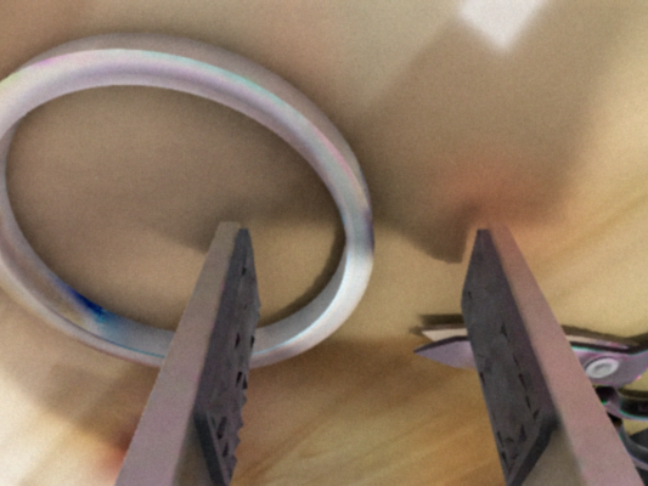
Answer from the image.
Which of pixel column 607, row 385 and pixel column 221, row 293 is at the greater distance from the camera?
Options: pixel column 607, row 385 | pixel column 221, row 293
pixel column 607, row 385
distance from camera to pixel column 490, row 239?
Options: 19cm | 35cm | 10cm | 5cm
10cm
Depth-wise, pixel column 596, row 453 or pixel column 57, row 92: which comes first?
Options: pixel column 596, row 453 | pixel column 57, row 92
pixel column 596, row 453
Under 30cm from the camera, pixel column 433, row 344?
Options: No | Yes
Yes
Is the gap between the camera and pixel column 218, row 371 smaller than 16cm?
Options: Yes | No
Yes
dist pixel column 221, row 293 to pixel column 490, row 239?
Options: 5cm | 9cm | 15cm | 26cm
5cm
